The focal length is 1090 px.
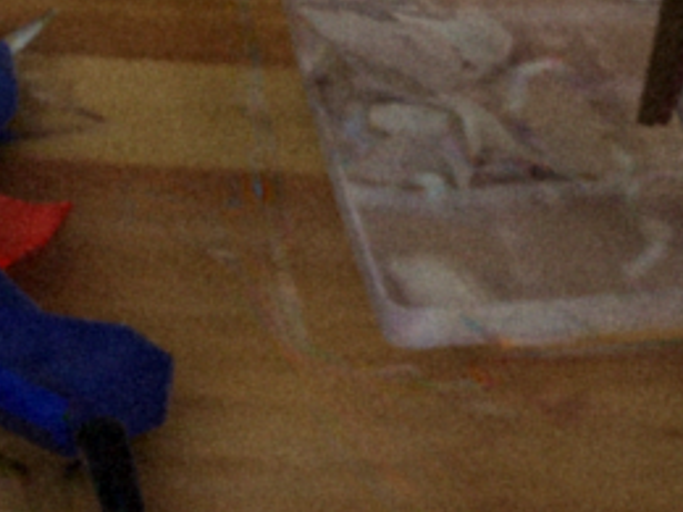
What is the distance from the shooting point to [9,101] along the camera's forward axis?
27.0 centimetres

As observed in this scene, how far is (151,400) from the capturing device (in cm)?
20.9

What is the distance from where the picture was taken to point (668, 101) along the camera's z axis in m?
0.243

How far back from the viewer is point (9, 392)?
20.6 centimetres

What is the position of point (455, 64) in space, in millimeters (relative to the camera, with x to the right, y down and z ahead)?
(32, -53, 299)

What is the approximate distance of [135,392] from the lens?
20.8 cm

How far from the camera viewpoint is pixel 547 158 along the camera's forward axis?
0.274m

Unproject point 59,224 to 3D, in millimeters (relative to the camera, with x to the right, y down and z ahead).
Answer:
(-62, -7, 243)

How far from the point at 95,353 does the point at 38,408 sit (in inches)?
0.56

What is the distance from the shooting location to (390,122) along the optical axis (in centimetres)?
28.0

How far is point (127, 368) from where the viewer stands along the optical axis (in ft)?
0.683

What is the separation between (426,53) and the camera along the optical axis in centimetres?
29.6

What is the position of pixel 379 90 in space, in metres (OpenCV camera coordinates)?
(0.010, -0.045, 0.297)
